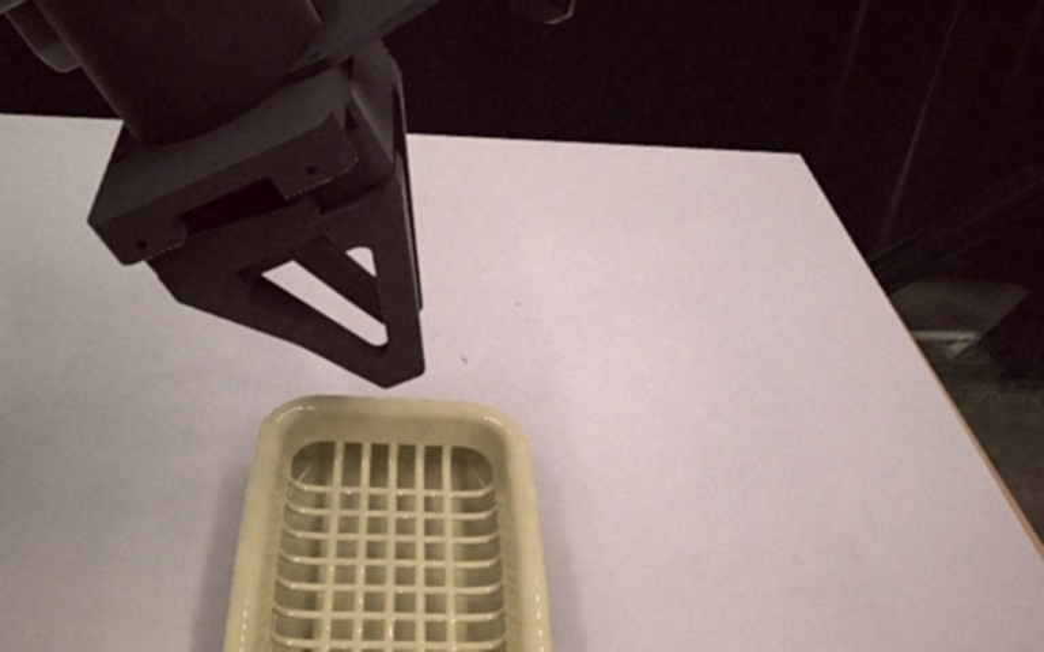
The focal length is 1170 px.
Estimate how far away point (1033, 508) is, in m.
1.392
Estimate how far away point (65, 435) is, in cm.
39.6
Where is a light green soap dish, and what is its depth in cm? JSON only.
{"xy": [499, 433], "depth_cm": 37.7}
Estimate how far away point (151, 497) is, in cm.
37.9
